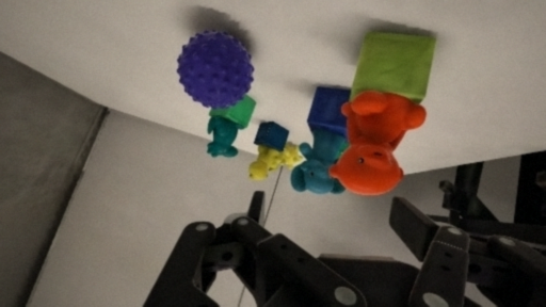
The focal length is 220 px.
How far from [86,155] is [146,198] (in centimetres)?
40.0

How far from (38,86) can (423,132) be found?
118.1 cm

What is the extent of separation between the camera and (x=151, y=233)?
96.9 cm

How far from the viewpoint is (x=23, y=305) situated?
1.008 m

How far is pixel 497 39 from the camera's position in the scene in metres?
0.167

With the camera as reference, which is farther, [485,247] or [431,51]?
[431,51]

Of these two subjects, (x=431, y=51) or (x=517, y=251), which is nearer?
(x=517, y=251)

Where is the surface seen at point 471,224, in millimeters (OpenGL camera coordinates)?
(371, -132, -420)

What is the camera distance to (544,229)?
0.307m

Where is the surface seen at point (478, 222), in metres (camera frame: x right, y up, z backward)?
(0.373, -0.125, -0.408)

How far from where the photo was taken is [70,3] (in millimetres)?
302

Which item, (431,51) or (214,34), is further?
(214,34)

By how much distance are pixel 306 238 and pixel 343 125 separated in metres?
0.800

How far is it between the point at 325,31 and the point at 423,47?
83 mm

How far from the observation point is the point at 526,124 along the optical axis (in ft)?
0.810

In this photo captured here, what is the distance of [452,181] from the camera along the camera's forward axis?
101.6cm

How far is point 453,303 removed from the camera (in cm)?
6.3

